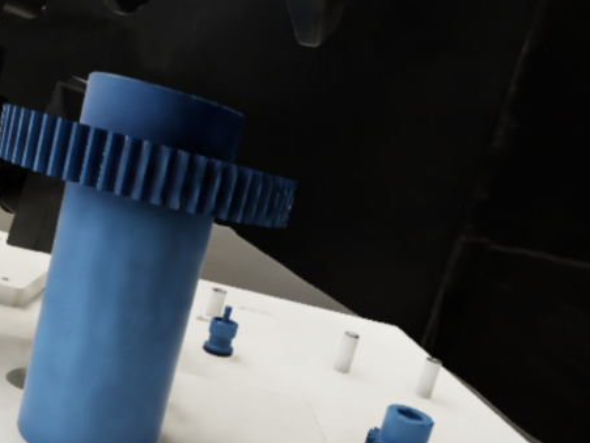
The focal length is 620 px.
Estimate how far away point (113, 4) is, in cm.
14.0
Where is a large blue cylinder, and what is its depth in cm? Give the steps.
Position in the image: (83, 379)
Endpoints: (39, 313), (181, 349)
Apparent size = sqrt((181 - 39)^2 + (349 - 313)^2) = 146 px
Physical size ≈ 3.1 cm
Depth = focal length * physical size / apparent size = 620 * 3.1 / 146 = 13.2 cm
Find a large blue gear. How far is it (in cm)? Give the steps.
Position in the image: (185, 129)
Endpoints: (3, 104), (298, 182)
Apparent size = sqrt((298 - 3)^2 + (182 - 104)^2) = 305 px
Physical size ≈ 5.7 cm
Depth = focal length * physical size / apparent size = 620 * 5.7 / 305 = 11.6 cm
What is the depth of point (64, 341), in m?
0.127
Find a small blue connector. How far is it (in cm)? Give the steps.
Position in the image: (226, 330)
Endpoints: (216, 356), (227, 305)
Apparent size = sqrt((227 - 216)^2 + (356 - 305)^2) = 52 px
Physical size ≈ 2.3 cm
Depth = focal length * physical size / apparent size = 620 * 2.3 / 52 = 27.4 cm
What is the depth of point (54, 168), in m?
0.106
